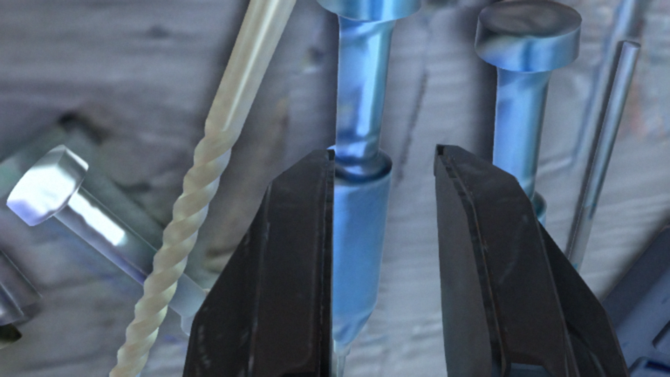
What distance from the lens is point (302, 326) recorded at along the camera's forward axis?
7.8 cm

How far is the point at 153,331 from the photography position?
15.7cm

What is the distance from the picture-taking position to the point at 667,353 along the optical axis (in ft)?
0.546

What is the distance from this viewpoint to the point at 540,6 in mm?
131

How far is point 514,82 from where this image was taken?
0.426ft

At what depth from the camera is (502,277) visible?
0.082 m

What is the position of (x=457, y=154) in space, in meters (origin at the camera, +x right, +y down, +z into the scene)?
(0.019, -0.005, 0.115)

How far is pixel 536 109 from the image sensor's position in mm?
133

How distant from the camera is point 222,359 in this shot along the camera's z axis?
0.083 meters

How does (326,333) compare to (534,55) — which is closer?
(326,333)

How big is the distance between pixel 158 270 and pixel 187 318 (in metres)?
0.019

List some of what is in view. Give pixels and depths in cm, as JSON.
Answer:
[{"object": "silver screwdriver", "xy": [117, 240], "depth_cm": 15.2}, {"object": "beige twisted rod", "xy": [236, 93], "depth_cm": 13.5}]

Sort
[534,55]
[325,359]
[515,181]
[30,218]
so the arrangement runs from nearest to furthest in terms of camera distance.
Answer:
[325,359]
[515,181]
[534,55]
[30,218]

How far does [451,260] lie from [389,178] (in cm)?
4.2

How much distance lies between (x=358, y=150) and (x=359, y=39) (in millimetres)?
22

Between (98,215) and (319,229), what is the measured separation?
0.075 meters

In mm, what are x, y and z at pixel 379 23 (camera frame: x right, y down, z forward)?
(7, -27, 122)

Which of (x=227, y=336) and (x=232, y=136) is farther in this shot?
(x=232, y=136)
